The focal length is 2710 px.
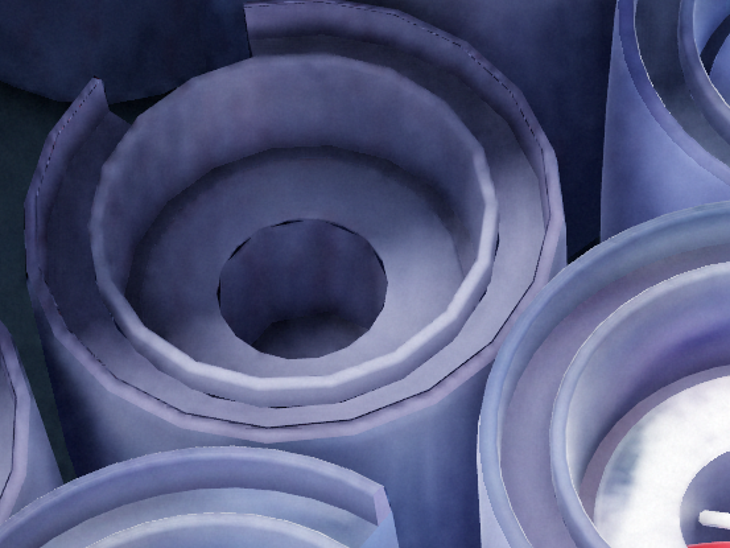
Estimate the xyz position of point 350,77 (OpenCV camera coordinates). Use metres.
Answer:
(-0.002, -0.033, 0.458)

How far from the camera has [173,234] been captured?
1.527ft

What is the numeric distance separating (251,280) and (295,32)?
0.145 feet

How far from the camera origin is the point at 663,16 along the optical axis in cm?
46.6

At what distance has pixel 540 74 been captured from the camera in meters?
0.491

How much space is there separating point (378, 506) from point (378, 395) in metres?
0.034

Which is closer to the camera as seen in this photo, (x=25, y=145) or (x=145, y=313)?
(x=145, y=313)

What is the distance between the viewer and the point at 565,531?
0.396 metres

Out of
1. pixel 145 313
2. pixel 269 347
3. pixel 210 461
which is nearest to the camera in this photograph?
pixel 210 461

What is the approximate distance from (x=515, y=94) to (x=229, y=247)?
0.056 meters

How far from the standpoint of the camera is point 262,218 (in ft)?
1.531

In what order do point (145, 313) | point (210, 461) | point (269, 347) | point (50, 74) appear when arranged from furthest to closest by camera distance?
point (50, 74) → point (269, 347) → point (145, 313) → point (210, 461)

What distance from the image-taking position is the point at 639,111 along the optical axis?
0.450 metres

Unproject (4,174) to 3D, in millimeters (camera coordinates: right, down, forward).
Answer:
(-78, -21, 586)

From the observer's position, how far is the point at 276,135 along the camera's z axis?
0.473 metres

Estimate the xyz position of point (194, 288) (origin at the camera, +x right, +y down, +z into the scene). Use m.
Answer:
(-0.029, 0.002, 0.459)

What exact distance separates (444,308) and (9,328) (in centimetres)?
14.1

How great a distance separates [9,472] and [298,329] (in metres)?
0.083

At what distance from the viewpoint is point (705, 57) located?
48.2cm

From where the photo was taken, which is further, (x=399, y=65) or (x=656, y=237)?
(x=399, y=65)

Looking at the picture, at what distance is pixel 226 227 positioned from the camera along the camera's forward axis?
1.528 feet

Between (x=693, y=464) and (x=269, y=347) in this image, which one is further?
(x=269, y=347)

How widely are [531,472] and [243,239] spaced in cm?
8.4
